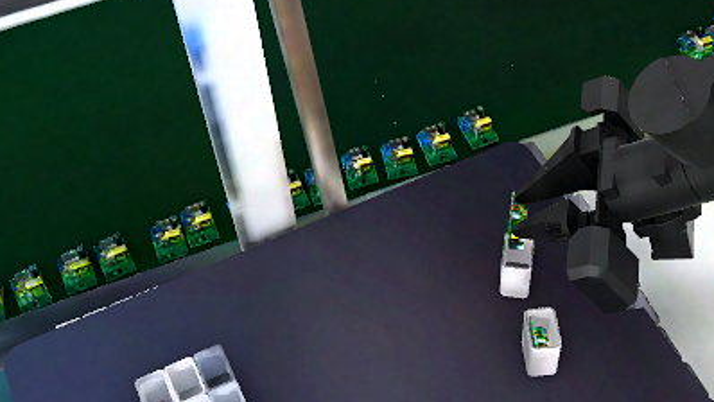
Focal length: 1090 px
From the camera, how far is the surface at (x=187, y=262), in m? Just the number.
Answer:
1.057
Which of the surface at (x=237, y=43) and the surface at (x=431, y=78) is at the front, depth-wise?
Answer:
surface at (x=237, y=43)
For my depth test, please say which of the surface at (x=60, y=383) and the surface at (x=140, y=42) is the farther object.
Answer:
surface at (x=140, y=42)
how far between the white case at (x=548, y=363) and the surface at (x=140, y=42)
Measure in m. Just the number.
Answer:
0.638
